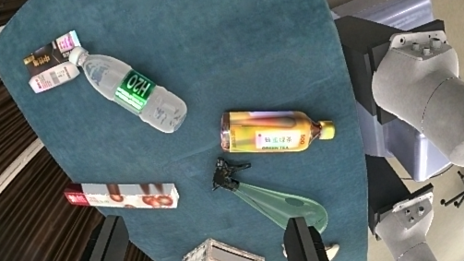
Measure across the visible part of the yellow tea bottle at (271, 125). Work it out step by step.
True size ≈ 6.9 cm
Edges: (271, 111), (271, 151)
Size in the image = 151 − 111 = 40 px
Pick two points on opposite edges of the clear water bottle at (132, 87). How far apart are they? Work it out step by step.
True size ≈ 6.2 cm
Edges: (121, 106), (141, 74)
Size in the image = √((141 − 121)² + (106 − 74)²) = 38 px
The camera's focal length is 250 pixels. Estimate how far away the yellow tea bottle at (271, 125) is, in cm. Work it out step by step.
Distance = focal length × true size / size in the image = 250 × 6.9 / 40 = 43.1 cm
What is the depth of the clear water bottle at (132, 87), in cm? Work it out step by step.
Distance = focal length × true size / size in the image = 250 × 6.2 / 38 = 40.8 cm
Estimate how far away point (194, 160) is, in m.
0.508
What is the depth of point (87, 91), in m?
0.451
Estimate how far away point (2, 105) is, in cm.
68.8
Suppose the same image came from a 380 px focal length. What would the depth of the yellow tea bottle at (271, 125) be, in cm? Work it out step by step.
Distance = focal length × true size / size in the image = 380 × 6.9 / 40 = 65.5 cm
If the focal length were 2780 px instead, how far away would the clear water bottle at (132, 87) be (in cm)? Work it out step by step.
Distance = focal length × true size / size in the image = 2780 × 6.2 / 38 = 453.6 cm
